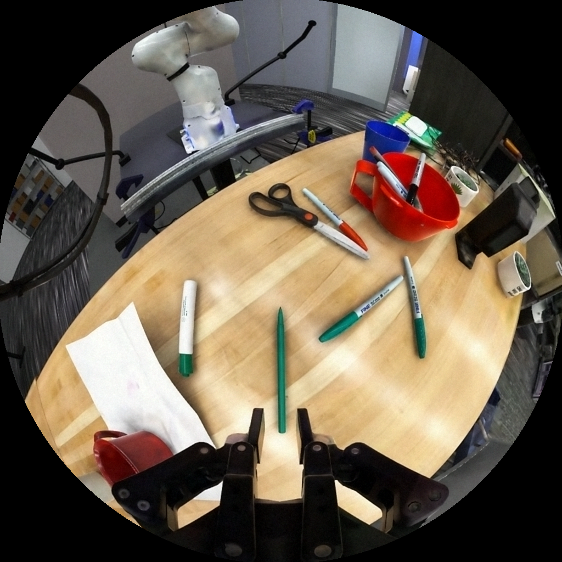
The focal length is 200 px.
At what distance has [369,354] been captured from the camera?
0.201 meters

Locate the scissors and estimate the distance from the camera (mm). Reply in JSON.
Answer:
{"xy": [312, 219], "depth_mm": 254}

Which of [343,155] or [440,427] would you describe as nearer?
[440,427]

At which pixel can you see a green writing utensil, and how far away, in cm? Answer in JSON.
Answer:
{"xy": [280, 378], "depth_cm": 19.1}

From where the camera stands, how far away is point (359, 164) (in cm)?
21.6

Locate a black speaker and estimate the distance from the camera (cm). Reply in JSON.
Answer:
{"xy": [484, 227], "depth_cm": 16.8}

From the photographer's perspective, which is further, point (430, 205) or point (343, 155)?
point (343, 155)

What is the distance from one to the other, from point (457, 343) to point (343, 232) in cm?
24.2

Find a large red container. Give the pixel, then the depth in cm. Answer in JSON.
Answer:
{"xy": [389, 203], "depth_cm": 20.1}

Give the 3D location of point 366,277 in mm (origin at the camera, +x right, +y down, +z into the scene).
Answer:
(111, -5, 236)

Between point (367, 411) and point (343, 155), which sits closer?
point (367, 411)

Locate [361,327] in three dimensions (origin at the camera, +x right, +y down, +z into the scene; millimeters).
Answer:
(96, 56, 214)

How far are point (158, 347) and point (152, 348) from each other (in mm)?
10

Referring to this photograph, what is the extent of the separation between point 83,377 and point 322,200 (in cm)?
48.9

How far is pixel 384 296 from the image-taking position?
218 mm

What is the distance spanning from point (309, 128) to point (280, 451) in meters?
0.835

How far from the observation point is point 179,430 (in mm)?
170

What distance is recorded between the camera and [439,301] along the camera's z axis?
0.707ft

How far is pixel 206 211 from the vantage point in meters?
0.293

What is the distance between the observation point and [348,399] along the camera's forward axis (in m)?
0.184

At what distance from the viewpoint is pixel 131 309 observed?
17.0cm
